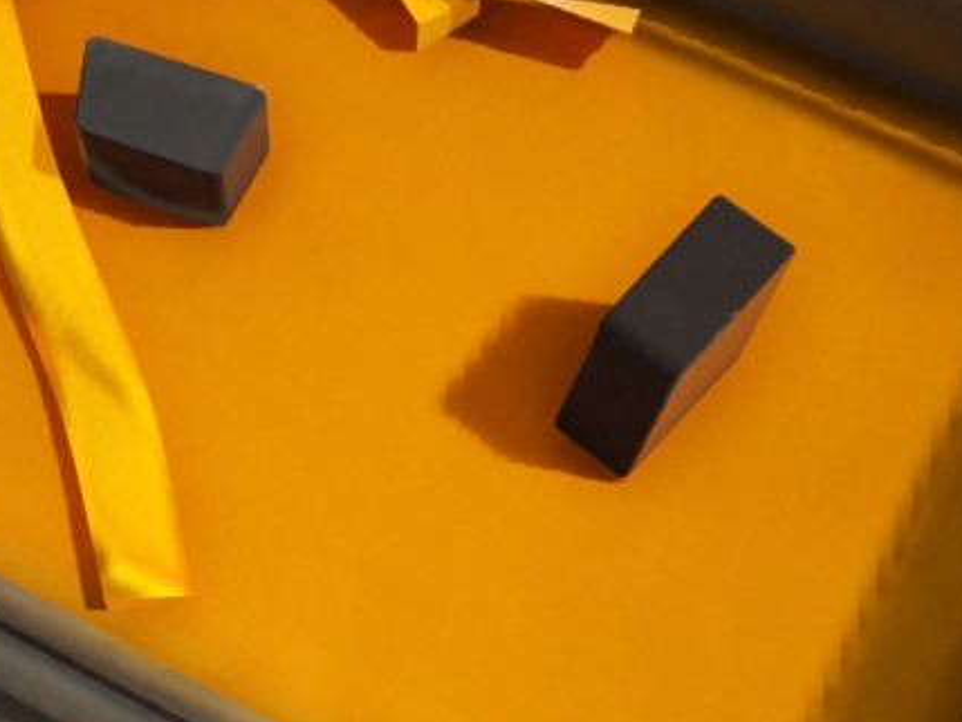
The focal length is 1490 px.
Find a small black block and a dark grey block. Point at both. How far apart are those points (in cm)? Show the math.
Small black block: at (685, 344), depth ≈ 14.7 cm
Dark grey block: at (164, 135), depth ≈ 16.6 cm
Difference across the image ≈ 6.0 cm
Depth difference = 16.6 - 14.7 = 1.9 cm
Total distance = √(difference across the image² + depth difference²) = √(6.0² + 1.9²) = 6.3 cm
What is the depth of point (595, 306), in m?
0.171
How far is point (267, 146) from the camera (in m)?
0.176
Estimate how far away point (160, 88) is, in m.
0.169
